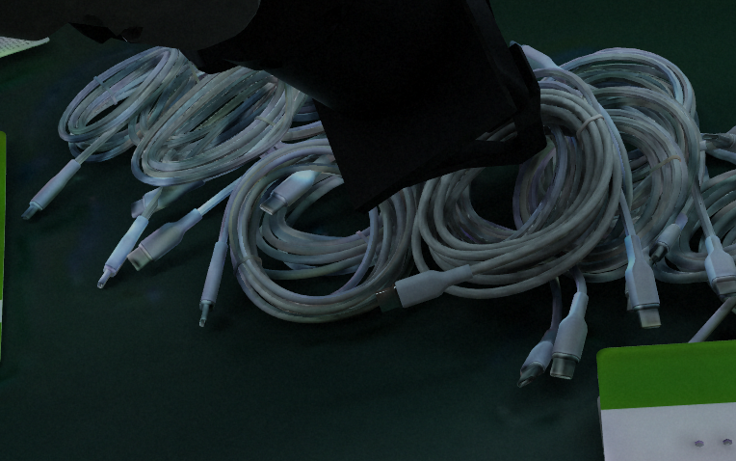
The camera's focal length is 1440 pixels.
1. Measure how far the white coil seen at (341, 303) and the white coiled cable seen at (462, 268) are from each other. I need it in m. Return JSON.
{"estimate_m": 0.064}
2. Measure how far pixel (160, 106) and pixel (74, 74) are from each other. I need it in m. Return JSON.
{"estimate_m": 0.113}
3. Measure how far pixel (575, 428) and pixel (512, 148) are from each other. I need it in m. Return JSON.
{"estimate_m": 0.118}
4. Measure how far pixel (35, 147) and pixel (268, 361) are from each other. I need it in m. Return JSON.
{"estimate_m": 0.227}
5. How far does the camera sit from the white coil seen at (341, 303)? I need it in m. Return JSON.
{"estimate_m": 0.568}
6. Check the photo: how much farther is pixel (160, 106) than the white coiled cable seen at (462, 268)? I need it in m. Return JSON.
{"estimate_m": 0.166}
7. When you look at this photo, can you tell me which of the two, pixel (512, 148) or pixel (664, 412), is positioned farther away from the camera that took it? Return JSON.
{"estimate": "pixel (512, 148)"}
